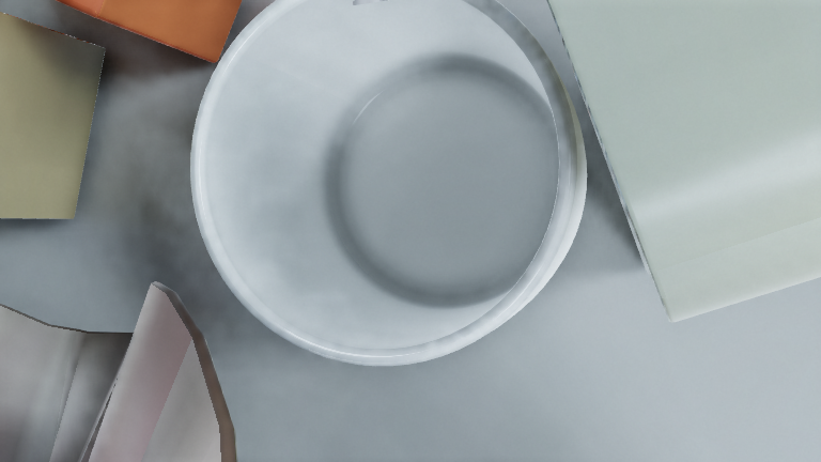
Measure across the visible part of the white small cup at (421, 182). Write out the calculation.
True size: about 6.0 cm
Edge pixels: (191, 182), (586, 182)
Size in the image = 586 - 191 = 395 px
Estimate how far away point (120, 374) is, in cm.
7.2
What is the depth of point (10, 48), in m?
0.174
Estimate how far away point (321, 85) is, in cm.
16.8
